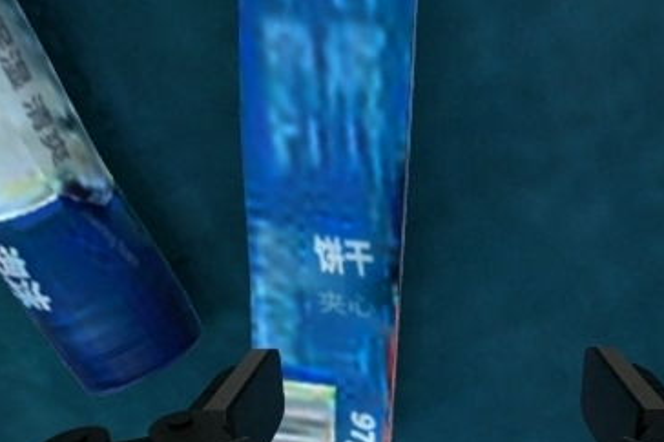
Q: Where does the spot at pixel column 360, row 229 sit laterally compared with the fingertips, in centimeters? Answer in a sentence.
A: The side-to-side move that centers the gripper on the spot at pixel column 360, row 229 is 2.3 cm to the left.
Q: Along the gripper's axis, how far is the spot at pixel column 103, row 320 ahead of the jaws, in centimeters? Answer in a sentence.
A: Measured along the approach axis, the fingertips are short of the spot at pixel column 103, row 320 by 2.8 cm.
Q: I want to point straight at the spot at pixel column 329, row 287. In my camera view, up or down? Answer in a sentence.
A: As shown by the wrist cam, the gripper reaches the spot at pixel column 329, row 287 in aim by moving up.
Q: What is the two-direction offset between the gripper axis and the spot at pixel column 103, row 320, in centimeters? Answer in a sentence.
A: The gripper is lined up with the spot at pixel column 103, row 320 once it moves 11.4 cm to the left and 0.4 cm up.
Q: The spot at pixel column 329, row 287 is on the left or the right of the end effector? Answer in a sentence.
A: With respect to the fingers, the spot at pixel column 329, row 287 is located on the left.
Q: Would the gripper still be short of the spot at pixel column 360, row 229 after advancing 2 cm in the direction it points? Answer yes or no.
A: yes
Q: Hand frame: the spot at pixel column 360, row 229's up/down offset from the tool axis, in centimeters? Answer in a sentence.
A: The gripper's vertical error to the spot at pixel column 360, row 229, expressed in its own frame, is 3.6 cm up.
